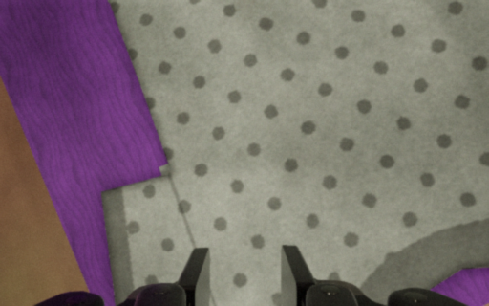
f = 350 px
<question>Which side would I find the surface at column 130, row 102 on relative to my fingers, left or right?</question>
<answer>Left.</answer>
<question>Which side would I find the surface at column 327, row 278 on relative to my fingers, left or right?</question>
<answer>Right.</answer>
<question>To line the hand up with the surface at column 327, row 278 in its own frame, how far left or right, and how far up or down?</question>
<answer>Right 5 centimeters and down 3 centimeters.</answer>
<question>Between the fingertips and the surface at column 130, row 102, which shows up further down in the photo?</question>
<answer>The fingertips.</answer>
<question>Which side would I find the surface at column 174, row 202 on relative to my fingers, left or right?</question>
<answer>Left.</answer>
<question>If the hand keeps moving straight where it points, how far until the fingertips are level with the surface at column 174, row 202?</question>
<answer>9 centimeters.</answer>
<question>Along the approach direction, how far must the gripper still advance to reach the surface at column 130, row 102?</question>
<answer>11 centimeters.</answer>
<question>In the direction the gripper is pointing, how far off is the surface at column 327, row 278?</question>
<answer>8 centimeters.</answer>
